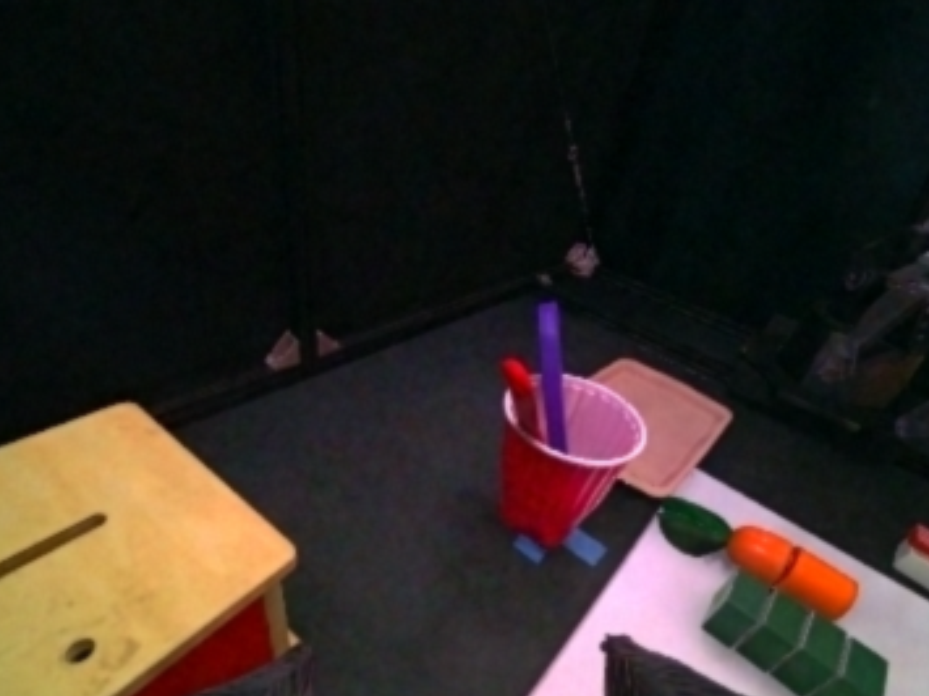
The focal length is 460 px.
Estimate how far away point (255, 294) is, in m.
0.419
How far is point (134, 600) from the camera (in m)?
0.178
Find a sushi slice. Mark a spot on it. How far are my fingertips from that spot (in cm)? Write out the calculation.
Where the fingertips would meet: pixel (458, 651), depth ≈ 9.2 cm
Sushi slice: pixel (775, 616), depth ≈ 29.9 cm
Ahead = object depth − fingertip depth = 29.9 − 9.2 = 20.7 cm
Right of the fingertips ≈ 20.1 cm
Down from the fingertips ≈ 8.6 cm
Distance = √(ahead² + right² + down²) = √(20.7² + 20.1² + 8.6²) = 30.1 cm
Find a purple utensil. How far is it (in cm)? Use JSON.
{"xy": [550, 351], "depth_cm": 33.1}
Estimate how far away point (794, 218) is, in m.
0.682
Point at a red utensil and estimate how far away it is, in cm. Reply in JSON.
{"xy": [519, 380], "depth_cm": 23.3}
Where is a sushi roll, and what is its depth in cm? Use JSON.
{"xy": [864, 676], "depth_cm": 27.5}
